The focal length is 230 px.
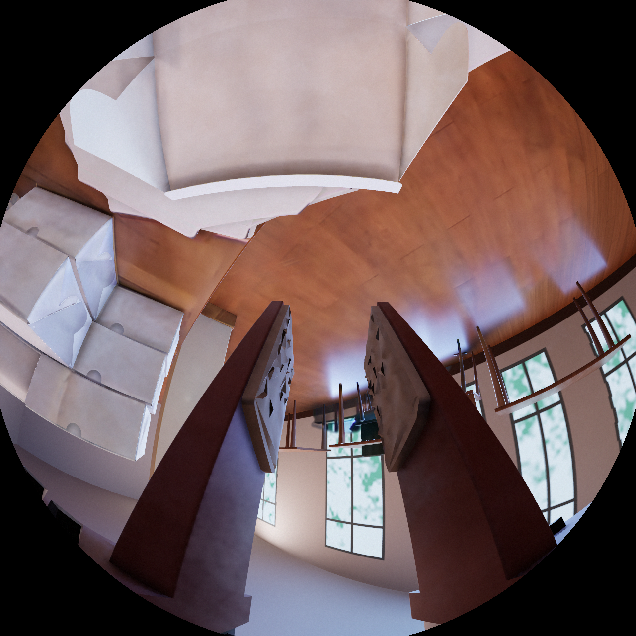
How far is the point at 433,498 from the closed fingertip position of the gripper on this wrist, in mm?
52

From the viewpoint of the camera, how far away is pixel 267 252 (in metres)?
1.116

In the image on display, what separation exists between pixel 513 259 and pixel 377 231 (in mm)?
958

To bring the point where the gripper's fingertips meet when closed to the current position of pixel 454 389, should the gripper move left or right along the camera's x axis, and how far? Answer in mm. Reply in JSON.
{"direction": "right", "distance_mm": 17}

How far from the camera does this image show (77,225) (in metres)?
0.120

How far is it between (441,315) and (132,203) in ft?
5.783

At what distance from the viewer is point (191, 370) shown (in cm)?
116.3

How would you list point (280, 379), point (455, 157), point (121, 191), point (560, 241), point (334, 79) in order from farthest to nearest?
1. point (560, 241)
2. point (455, 157)
3. point (121, 191)
4. point (334, 79)
5. point (280, 379)

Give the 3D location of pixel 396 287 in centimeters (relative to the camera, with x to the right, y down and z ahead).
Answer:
(47.1, -18.4, 130.8)

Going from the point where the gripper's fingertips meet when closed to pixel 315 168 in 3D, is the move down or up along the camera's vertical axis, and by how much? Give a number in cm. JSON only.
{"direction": "up", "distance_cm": 10.0}

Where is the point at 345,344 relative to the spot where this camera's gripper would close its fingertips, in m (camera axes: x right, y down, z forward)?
(0.219, 0.208, 1.786)

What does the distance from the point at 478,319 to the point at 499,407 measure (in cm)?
73.0

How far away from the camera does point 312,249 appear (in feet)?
3.625

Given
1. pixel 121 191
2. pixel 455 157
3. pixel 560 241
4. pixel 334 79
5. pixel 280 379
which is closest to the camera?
pixel 280 379

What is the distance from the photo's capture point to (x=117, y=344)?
7.84 inches

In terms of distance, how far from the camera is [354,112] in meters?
0.094

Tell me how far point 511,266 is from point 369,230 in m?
1.018

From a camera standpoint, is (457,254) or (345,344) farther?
(345,344)

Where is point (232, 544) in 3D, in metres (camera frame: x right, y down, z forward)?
(-0.011, 0.030, 0.018)

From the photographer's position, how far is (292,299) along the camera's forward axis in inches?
55.83

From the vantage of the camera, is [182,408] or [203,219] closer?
[203,219]

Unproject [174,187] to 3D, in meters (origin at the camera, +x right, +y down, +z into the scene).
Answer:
(-0.103, -0.093, 0.121)

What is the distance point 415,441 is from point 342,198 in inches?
39.35

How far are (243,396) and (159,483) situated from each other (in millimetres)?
17

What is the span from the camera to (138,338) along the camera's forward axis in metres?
0.227

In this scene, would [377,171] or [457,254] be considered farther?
[457,254]

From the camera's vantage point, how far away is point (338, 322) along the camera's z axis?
5.269 feet
